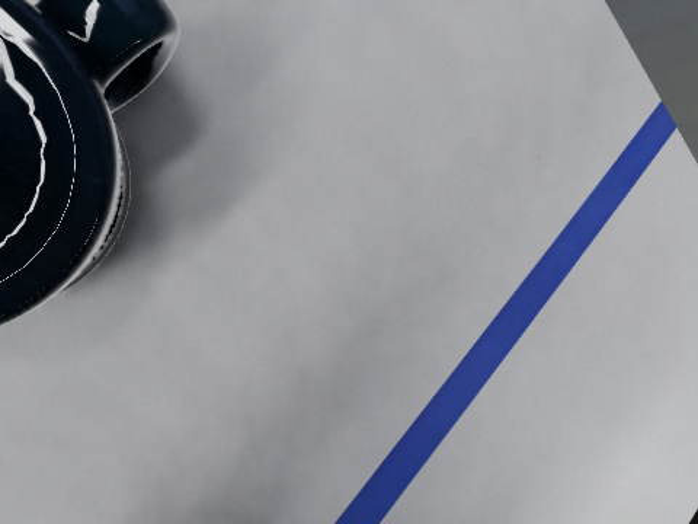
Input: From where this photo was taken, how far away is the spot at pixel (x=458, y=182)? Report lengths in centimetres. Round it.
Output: The spot at pixel (x=458, y=182) sits 29 centimeters from the camera.
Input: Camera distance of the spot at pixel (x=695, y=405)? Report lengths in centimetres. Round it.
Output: Looking through the camera, the spot at pixel (x=695, y=405) is about 39 centimeters away.
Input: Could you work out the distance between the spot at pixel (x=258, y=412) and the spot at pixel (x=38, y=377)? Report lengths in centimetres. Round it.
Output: From the spot at pixel (x=258, y=412) to the spot at pixel (x=38, y=377) it is 10 centimeters.
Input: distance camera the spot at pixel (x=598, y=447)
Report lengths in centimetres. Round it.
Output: The camera is separated from the spot at pixel (x=598, y=447) by 35 centimeters.
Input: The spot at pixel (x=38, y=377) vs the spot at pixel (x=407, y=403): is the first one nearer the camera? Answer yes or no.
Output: yes
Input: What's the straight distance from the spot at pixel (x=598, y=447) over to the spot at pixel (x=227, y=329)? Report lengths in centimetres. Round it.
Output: The real-world distance between the spot at pixel (x=598, y=447) and the spot at pixel (x=227, y=329) is approximately 27 centimeters.
